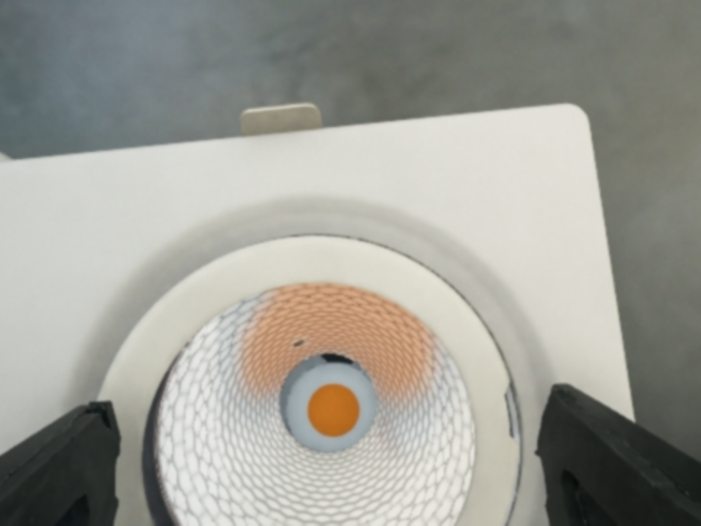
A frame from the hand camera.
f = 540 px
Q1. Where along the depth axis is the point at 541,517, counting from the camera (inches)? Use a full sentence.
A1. The point at 541,517 has a depth from the camera of 4.5 in.

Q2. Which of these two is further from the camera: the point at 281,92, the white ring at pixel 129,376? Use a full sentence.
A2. For the point at 281,92 versus the white ring at pixel 129,376, the deeper object is the point at 281,92.

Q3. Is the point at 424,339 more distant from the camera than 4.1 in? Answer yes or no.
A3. Yes.

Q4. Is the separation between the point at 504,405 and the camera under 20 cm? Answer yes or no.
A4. Yes.

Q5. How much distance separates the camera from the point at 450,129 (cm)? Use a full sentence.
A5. The range from the camera to the point at 450,129 is 11.8 cm.

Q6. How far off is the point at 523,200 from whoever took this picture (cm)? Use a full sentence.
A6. The z-distance from the camera to the point at 523,200 is 11.7 cm.

